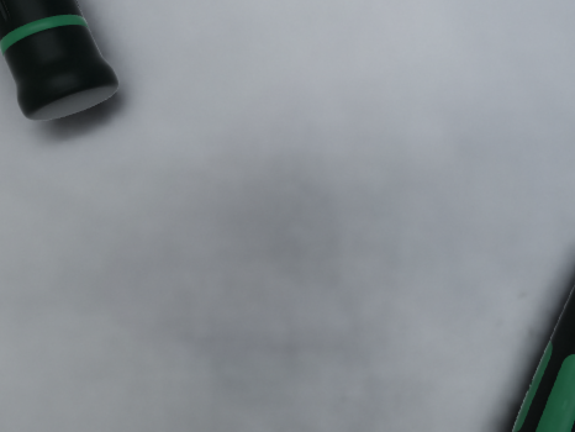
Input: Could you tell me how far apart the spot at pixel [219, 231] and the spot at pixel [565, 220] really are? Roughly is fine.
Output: 7 centimetres.
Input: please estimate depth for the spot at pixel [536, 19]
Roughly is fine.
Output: 15 centimetres.
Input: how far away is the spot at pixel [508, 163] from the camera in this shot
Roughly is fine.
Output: 15 centimetres.
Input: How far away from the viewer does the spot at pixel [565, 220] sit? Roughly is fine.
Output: 15 centimetres.
